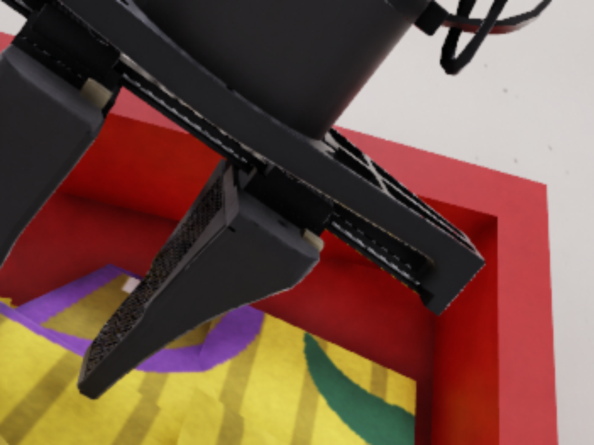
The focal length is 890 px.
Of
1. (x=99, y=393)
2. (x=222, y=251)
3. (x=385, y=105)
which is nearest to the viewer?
(x=222, y=251)

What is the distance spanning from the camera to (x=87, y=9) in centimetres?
18.4

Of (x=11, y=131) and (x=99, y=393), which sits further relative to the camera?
(x=99, y=393)

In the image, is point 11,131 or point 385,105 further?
point 385,105

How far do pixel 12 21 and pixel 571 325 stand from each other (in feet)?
0.922

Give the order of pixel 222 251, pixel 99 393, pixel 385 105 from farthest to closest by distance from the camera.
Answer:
pixel 385 105 > pixel 99 393 > pixel 222 251

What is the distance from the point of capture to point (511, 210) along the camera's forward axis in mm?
339

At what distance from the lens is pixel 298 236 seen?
0.707ft

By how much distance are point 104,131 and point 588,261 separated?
0.235 meters

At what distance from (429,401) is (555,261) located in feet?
0.350

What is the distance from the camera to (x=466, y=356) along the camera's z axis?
1.085 feet

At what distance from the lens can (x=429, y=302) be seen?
232 millimetres

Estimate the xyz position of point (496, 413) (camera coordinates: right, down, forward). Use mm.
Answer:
(67, 64, 294)

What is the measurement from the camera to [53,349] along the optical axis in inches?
10.23

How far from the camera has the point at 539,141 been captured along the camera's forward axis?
0.451 metres

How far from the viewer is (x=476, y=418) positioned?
30.8 cm

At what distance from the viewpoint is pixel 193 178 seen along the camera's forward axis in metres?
0.337

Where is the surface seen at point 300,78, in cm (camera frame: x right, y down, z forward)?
(0.1, -3.0, 19.1)

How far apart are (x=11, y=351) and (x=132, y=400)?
0.038 metres

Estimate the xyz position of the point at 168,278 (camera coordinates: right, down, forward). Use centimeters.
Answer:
(-3.1, 1.4, 21.8)

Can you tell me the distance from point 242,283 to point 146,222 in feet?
0.509
